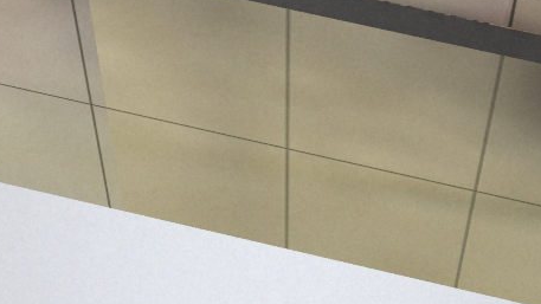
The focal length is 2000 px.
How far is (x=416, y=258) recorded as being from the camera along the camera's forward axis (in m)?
3.720

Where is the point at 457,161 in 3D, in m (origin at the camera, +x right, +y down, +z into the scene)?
(0.311, 0.016, 3.327)

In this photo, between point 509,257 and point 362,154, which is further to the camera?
point 509,257

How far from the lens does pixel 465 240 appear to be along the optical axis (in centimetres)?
359.5

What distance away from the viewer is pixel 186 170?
3.632 m

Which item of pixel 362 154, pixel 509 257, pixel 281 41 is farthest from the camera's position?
pixel 509 257

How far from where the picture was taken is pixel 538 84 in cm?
303.4

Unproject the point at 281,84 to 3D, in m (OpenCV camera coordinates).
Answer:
(0.017, -0.110, 3.243)

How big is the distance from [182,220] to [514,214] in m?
0.705

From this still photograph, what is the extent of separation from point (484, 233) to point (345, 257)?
34.9 centimetres

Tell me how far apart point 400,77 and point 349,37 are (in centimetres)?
12.4

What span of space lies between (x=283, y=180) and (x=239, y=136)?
0.156 metres

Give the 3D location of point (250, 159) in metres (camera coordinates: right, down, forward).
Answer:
(-0.035, 0.013, 3.520)

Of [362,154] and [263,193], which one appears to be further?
[263,193]

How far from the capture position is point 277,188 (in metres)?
3.601

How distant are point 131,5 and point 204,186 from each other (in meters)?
0.621

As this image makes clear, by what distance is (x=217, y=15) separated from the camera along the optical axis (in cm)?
309.5

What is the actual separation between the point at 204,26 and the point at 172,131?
406 millimetres

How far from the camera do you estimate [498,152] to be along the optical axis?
3.260m

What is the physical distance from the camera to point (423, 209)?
11.570 ft

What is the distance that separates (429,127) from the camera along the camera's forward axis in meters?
3.245

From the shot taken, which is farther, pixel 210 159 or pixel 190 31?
pixel 210 159

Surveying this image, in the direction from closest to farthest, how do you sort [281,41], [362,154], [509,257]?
[281,41]
[362,154]
[509,257]
